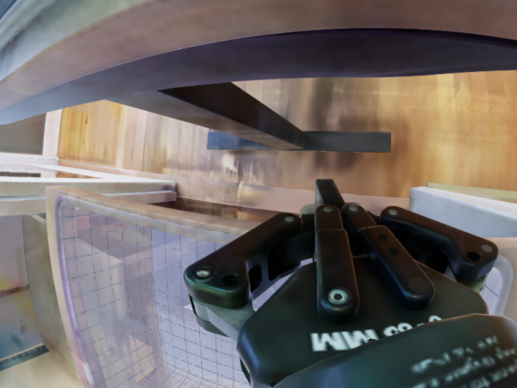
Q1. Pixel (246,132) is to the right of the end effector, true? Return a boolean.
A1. false

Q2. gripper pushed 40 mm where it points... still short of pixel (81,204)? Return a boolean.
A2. true

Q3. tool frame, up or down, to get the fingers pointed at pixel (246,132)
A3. down

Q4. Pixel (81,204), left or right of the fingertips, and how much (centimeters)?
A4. left by 26.7 cm

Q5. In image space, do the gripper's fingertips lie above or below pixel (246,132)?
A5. below

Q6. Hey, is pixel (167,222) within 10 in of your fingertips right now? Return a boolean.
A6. true

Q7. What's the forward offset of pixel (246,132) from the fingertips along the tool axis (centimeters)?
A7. 31.5 cm

